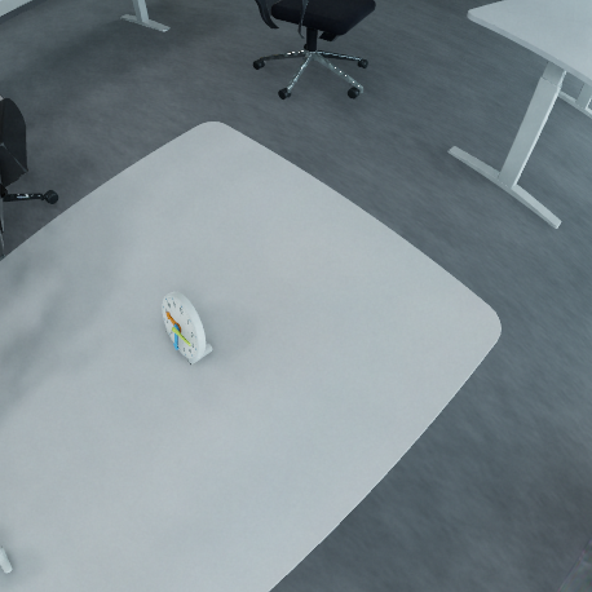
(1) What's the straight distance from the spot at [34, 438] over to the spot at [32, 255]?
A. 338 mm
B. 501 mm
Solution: A
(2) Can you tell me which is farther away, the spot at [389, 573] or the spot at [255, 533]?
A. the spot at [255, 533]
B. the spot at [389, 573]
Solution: B
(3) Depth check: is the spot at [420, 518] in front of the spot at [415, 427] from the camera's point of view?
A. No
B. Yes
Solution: A
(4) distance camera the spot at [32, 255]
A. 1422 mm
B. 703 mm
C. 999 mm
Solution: B
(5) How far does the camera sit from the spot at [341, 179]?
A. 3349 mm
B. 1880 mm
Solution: B
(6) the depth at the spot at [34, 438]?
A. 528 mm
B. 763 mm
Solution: A
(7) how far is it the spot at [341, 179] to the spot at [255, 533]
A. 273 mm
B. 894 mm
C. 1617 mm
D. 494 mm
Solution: C
